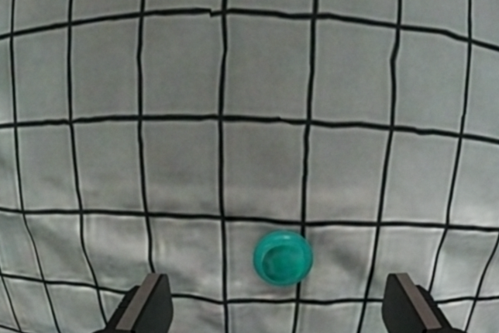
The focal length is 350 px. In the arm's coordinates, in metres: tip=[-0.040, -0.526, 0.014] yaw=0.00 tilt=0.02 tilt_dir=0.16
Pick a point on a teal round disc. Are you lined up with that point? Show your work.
Teal round disc: pixel (290, 248)
Going straight down, the gripper lands at: (276, 258)
Gap right in the picture ~ 0.007 m
Gap up in the picture ~ 0.004 m
Picture right, in the arm's axes = (cos(yaw), sin(yaw)) = (cos(0.00), sin(0.00)) = (1.000, 0.000)
Picture up, in the arm's axes = (-sin(yaw), cos(yaw)) = (0.000, 1.000)
Move = gap right * picture right + gap up * picture up = 0.007 * (1.000, 0.000) + 0.004 * (0.000, 1.000) = (0.007, 0.004) m
Target = tip + move = (-0.040, -0.526) + (0.007, 0.004) = (-0.033, -0.522) m
Distance to move = sqrt(0.007**2 + 0.004**2) = 0.008 m
Lined up (within 0.02 m)? 0.008 < 0.02, so yes
